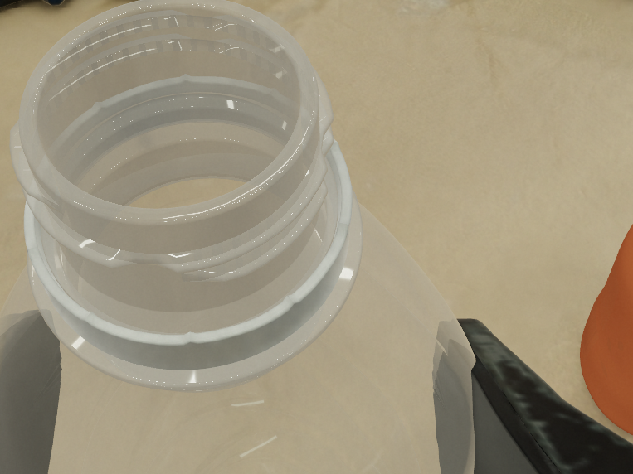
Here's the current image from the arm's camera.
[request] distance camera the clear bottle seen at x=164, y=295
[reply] About 8.8 cm.
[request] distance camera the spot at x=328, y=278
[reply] About 9.4 cm.
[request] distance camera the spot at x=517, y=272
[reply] About 38.7 cm.
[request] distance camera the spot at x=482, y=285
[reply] About 38.3 cm.
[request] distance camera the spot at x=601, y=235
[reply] About 39.6 cm.
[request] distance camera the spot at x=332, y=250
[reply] About 9.4 cm.
